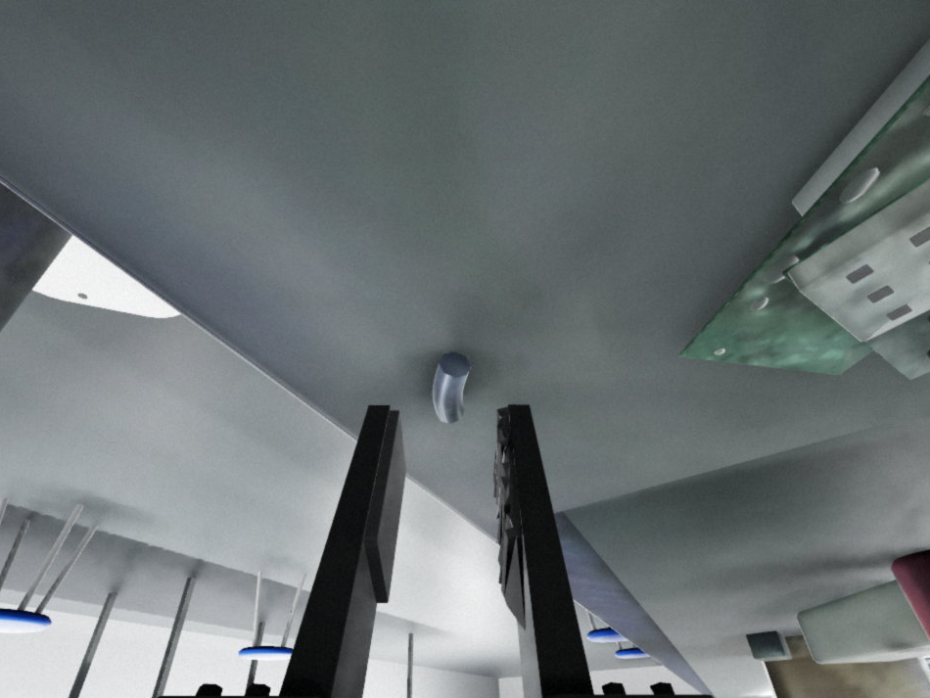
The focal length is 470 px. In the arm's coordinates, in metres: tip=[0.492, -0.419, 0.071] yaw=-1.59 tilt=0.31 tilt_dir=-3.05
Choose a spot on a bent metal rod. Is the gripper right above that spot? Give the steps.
Bent metal rod: at (450, 366)
Where the gripper would land: (449, 413)
Offset right in the image ≈ 0.002 m
Offset up in the image ≈ 0.020 m
Image right, in the arm's axes = (cos(yaw), sin(yaw)) = (cos(-1.59), sin(-1.59)) = (-0.019, -1.000)
Image up, in the arm's axes = (-sin(yaw), cos(yaw)) = (1.000, -0.019)
Move = offset right × image right + offset up × image up = 0.002 × (-0.019, -1.000) + 0.020 × (1.000, -0.019) = (0.020, -0.002) m
New position = tip + move = (0.492, -0.419) + (0.020, -0.002) = (0.512, -0.421) m
Distance to move = √(0.020² + (-0.002)²) = 0.02010 m
Lined up (within 0.02 m)? 0.02010 ≥ 0.02, so no
